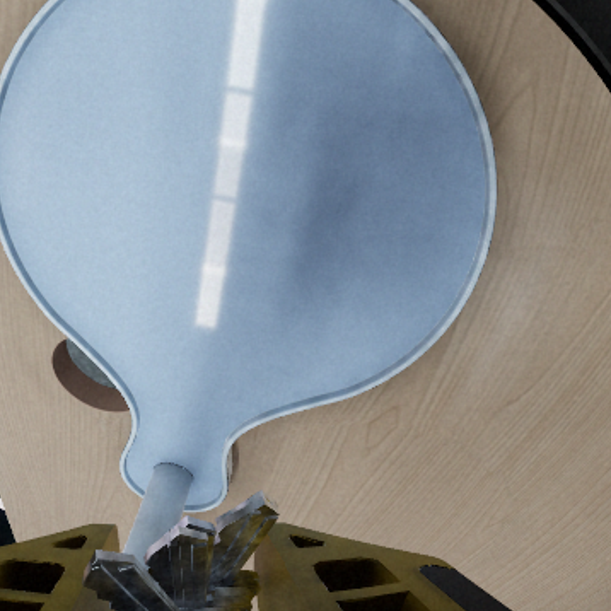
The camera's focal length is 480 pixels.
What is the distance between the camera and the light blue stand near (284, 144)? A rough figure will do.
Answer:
13 centimetres
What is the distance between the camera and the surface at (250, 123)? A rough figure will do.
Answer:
13 centimetres
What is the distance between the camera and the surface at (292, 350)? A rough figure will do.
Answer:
17 centimetres
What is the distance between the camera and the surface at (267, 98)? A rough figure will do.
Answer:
12 centimetres
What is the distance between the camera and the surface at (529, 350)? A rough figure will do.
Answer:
18 centimetres
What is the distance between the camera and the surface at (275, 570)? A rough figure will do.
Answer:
7 centimetres
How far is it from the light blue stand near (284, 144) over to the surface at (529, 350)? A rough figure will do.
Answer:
13 centimetres
